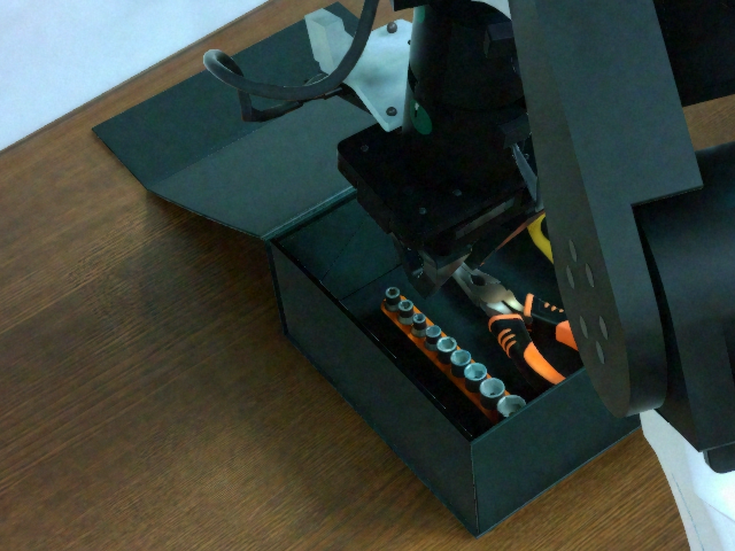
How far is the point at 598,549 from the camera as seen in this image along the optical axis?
2.640 feet

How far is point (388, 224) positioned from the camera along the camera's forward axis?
0.727 metres

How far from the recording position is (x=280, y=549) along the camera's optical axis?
0.825 meters

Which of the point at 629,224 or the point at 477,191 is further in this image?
the point at 477,191

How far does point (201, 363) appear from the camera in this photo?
91.9cm

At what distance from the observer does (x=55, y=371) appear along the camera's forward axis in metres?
0.927

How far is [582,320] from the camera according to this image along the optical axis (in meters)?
0.424

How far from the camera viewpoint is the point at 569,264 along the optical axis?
422mm

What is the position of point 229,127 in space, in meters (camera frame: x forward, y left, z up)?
(1.055, 0.092, 0.098)

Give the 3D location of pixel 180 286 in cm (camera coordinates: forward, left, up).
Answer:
(96.3, 11.3, -0.7)

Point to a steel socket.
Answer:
(487, 401)

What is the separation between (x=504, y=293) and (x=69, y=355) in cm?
25.7

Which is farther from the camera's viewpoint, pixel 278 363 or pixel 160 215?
pixel 160 215

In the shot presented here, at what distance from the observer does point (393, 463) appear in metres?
0.855

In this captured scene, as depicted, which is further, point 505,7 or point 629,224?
point 505,7

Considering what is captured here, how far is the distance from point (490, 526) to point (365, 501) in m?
0.069

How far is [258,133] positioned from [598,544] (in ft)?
1.241

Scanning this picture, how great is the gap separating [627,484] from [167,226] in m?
0.342
